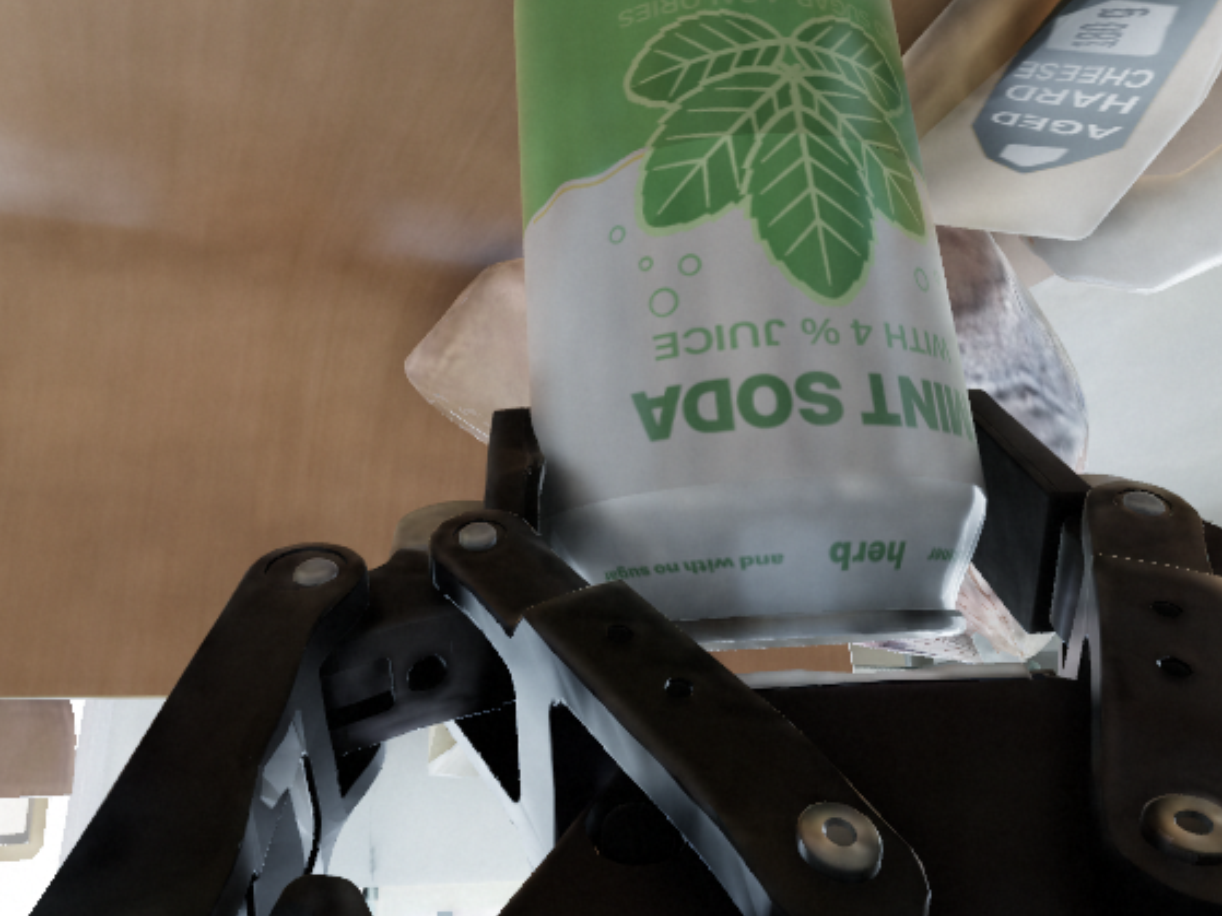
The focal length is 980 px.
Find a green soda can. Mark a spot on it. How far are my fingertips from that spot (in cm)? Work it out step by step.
Where the fingertips would meet: pixel (723, 438), depth ≈ 16.9 cm
Green soda can: pixel (713, 372), depth ≈ 12.4 cm
Forward = object depth − fingertip depth = 12.4 − 16.9 = -4.5 cm
Right of the fingertips ≈ -0.9 cm
Down from the fingertips ≈ -1.3 cm
Straight-line distance = √(forward² + right² + down²) = √((-4.5)² + (-0.9)² + (-1.3)²) = 4.8 cm
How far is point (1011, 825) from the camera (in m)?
0.077
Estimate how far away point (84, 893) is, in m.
0.070
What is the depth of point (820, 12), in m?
0.143
